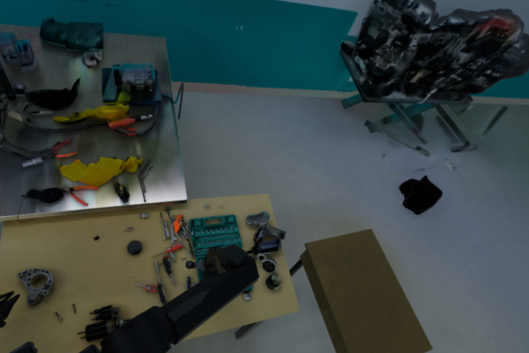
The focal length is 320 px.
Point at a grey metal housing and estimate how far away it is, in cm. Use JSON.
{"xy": [34, 293], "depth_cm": 120.7}
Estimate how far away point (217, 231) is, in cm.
155.7
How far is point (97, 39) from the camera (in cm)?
197.9
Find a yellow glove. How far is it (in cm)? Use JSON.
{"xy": [102, 111], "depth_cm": 167.1}
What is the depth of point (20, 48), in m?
1.66
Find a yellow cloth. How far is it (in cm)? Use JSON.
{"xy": [109, 166], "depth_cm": 153.8}
